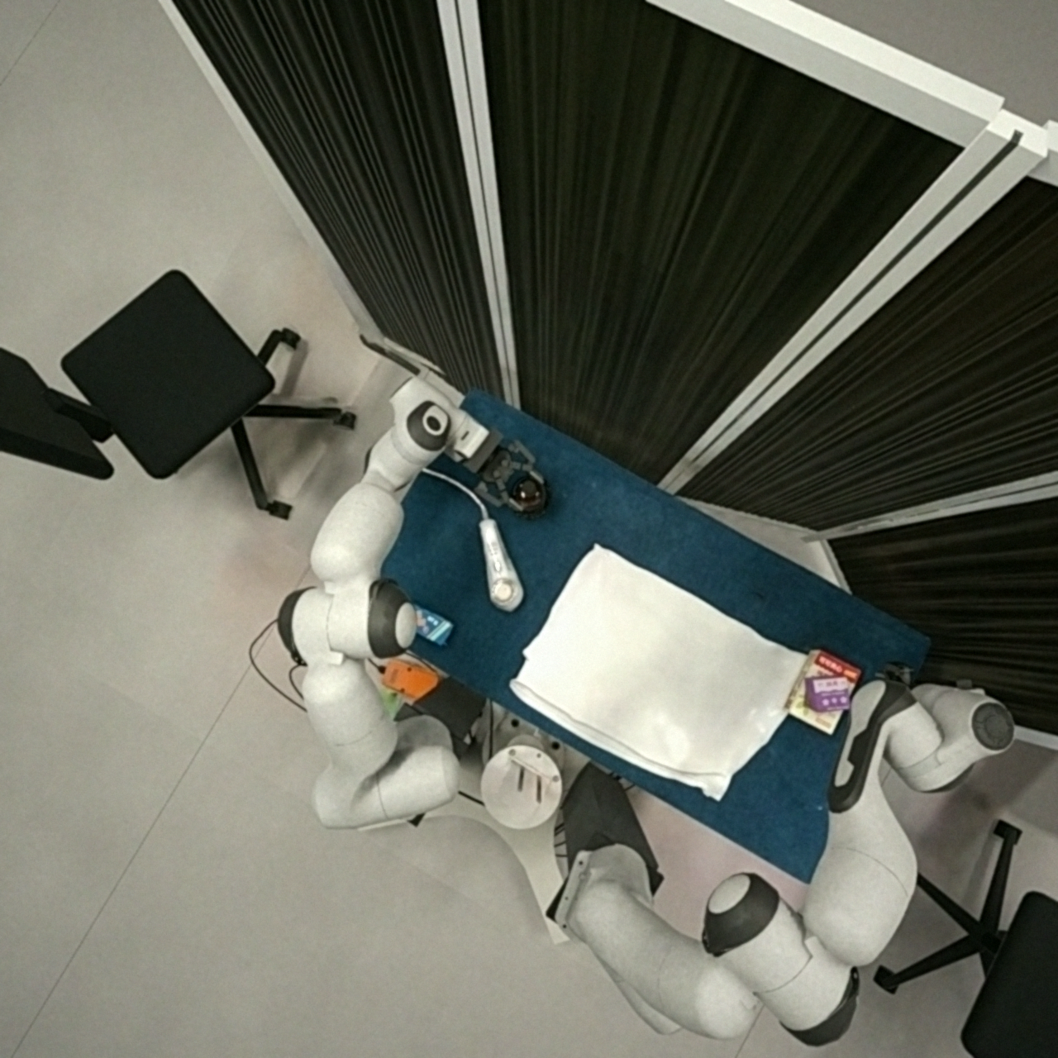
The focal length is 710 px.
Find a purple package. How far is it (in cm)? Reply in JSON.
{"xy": [832, 695], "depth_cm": 147.4}
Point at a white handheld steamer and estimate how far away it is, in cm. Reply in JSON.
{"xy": [496, 561], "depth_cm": 151.7}
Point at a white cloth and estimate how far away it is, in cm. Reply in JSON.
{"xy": [701, 666], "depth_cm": 156.5}
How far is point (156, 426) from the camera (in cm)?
186.4
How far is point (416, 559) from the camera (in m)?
1.61
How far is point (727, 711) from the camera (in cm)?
155.2
